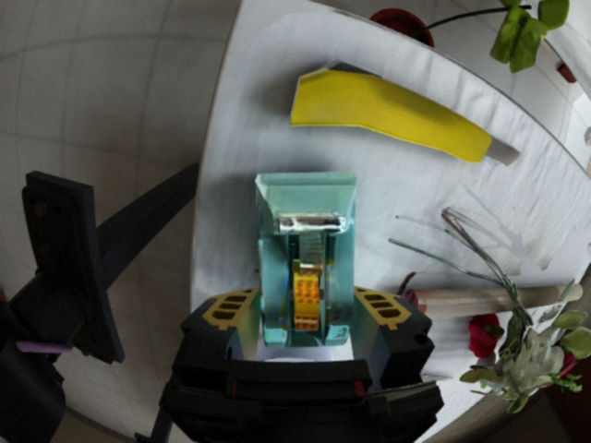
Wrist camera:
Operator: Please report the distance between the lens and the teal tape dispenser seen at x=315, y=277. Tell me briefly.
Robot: 124mm or so.
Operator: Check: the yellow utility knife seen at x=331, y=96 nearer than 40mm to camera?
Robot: no
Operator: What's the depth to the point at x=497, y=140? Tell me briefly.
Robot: About 126mm from the camera.
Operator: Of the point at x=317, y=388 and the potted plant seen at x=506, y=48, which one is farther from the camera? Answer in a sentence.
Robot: It's the potted plant seen at x=506, y=48.
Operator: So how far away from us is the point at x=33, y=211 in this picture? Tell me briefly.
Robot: About 129mm from the camera.
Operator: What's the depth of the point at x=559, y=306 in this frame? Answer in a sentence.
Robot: The camera is 143mm from the point at x=559, y=306.
